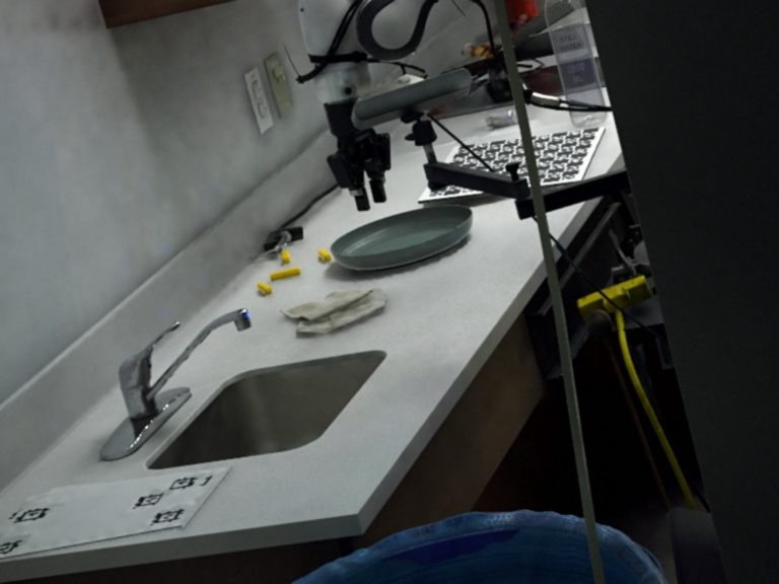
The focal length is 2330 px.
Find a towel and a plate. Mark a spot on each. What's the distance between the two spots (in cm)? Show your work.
Towel: pixel (322, 315), depth ≈ 366.1 cm
Plate: pixel (397, 241), depth ≈ 400.2 cm
Difference across the image ≈ 17.1 cm
Depth difference = 400.2 - 366.1 = 34.1 cm
Distance = sqrt(difference across the image^2 + depth difference^2) = sqrt(17.1^2 + 34.1^2) = 38.1 cm
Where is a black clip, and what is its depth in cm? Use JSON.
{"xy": [280, 234], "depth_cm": 420.0}
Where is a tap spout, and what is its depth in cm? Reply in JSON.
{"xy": [145, 397], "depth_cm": 335.4}
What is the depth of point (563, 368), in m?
2.009
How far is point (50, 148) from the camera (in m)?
3.569
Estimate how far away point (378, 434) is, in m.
3.072
